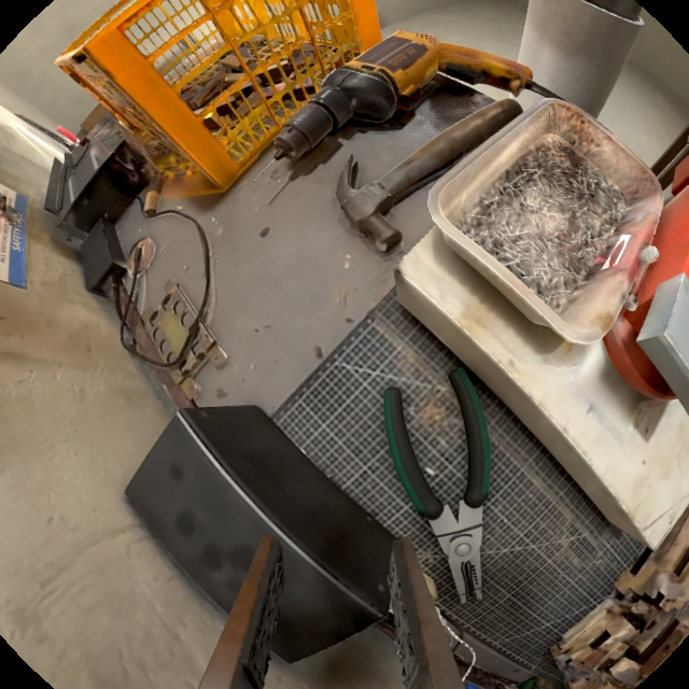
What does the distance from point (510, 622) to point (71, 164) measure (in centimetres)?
81.2

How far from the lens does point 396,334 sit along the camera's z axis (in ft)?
0.81

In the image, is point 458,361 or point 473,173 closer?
point 473,173

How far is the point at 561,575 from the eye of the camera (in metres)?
0.18

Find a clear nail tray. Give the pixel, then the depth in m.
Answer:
(494, 236), 0.161 m

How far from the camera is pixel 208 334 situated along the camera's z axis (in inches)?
10.95

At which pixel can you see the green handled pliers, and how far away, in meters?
[463, 542], 0.201 meters

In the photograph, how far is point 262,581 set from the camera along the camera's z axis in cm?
7.2

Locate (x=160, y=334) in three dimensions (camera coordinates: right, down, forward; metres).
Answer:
(-0.196, -0.011, 0.292)

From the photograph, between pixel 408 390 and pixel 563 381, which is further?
pixel 408 390

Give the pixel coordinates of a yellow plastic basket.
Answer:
(125, 80)

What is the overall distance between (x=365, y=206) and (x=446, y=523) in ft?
0.89

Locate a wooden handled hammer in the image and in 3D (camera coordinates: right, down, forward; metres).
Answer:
[374,207], at (0.025, -0.116, 0.245)

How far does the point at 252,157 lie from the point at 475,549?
453mm

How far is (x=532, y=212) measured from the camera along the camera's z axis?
0.16 meters

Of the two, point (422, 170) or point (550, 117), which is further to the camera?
point (422, 170)

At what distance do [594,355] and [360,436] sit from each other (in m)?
0.18

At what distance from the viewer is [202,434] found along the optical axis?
0.16 meters

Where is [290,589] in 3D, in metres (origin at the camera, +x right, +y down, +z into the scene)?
(-0.030, 0.136, 0.134)

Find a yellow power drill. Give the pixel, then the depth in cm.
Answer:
(351,88), 23.4 cm

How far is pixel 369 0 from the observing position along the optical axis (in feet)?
0.66

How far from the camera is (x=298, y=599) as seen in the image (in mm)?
132
